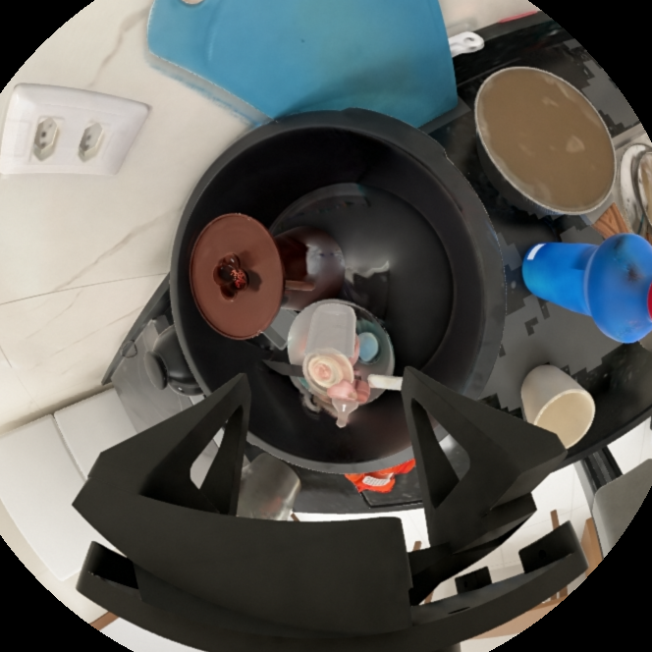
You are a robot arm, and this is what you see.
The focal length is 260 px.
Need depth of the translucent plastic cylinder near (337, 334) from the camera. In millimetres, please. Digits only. 311
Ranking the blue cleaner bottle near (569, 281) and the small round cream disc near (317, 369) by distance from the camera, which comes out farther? small round cream disc
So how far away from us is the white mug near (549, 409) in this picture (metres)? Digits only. 0.26
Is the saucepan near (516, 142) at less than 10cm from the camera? No.
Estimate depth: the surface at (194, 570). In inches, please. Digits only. 1
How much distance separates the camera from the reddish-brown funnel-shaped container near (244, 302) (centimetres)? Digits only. 26
